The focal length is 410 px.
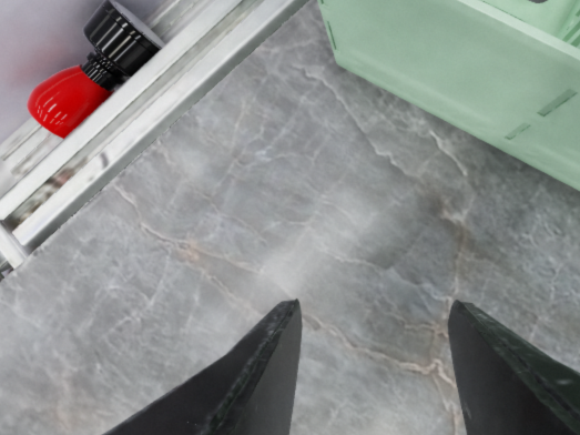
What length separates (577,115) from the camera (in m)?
0.104

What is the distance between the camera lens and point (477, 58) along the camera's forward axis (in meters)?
0.107

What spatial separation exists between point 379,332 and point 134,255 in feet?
0.398

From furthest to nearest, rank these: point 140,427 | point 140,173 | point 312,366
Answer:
point 140,173 > point 312,366 > point 140,427

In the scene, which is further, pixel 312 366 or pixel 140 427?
pixel 312 366

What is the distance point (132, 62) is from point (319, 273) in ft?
0.488

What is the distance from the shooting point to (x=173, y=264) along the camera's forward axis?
204mm

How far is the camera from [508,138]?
0.494 ft

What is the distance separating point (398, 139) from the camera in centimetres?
17.8

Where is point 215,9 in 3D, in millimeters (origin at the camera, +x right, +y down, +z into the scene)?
(-36, -109, 219)

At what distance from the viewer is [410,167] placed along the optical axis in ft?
0.581

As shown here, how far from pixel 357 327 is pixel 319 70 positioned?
0.120 metres

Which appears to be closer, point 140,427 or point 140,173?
point 140,427

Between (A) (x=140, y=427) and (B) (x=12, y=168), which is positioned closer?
(A) (x=140, y=427)

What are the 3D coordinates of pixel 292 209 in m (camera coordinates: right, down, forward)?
(0.003, -0.004, 0.190)

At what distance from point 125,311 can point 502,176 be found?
0.186 metres

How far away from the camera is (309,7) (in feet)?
0.621

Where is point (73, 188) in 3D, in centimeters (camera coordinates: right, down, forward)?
(-11.0, -1.6, 23.7)

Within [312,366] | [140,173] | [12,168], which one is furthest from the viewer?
[12,168]

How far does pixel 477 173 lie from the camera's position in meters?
0.170

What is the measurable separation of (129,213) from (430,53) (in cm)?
15.6

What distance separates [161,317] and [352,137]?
0.124 m

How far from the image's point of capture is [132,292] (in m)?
0.209
